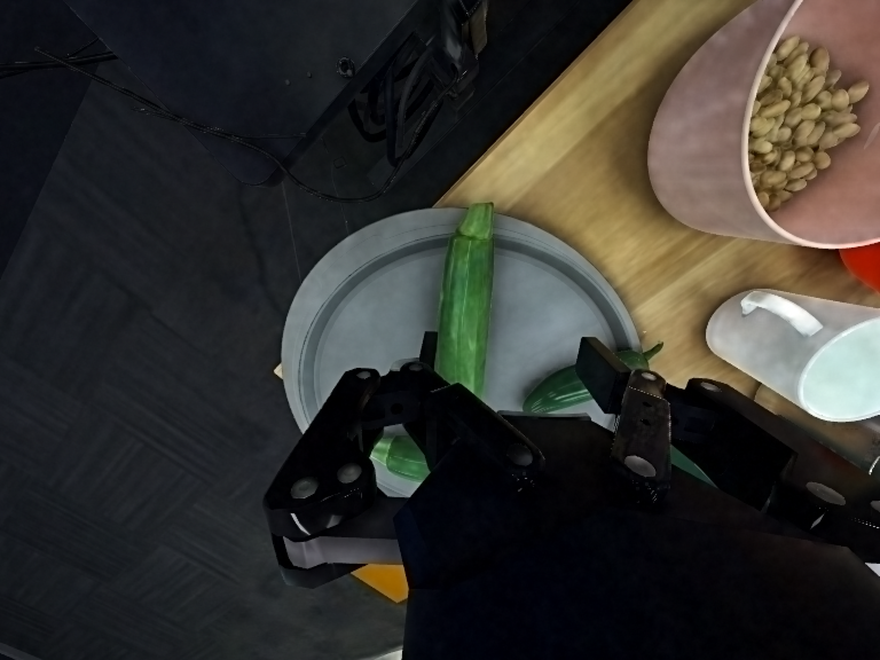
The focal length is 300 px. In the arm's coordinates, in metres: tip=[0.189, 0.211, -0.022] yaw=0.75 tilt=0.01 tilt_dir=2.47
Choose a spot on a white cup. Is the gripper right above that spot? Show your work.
White cup: at (823, 335)
Going straight down, the gripper lands at: (490, 309)
Error right in the image ≈ 0.187 m
Error up in the image ≈ 0.005 m (measured in the arm's xy plane; from this camera angle, the point appears below the landing spot)
Image right, in the arm's axes = (cos(yaw), sin(yaw)) = (cos(0.75), sin(0.75)) = (0.732, 0.682)
Image up, in the arm's axes = (-sin(yaw), cos(yaw)) = (-0.682, 0.732)
Move = error right × image right + error up × image up = 0.187 × (0.732, 0.682) + 0.005 × (-0.682, 0.732) = (0.133, 0.131) m
Goal = tip + move = (0.189, 0.211) + (0.133, 0.131) = (0.322, 0.342) m
Distance to move = √(0.133² + 0.131²) = 0.187 m
Lined up (within 0.02 m)? 0.187 ≥ 0.02, so no
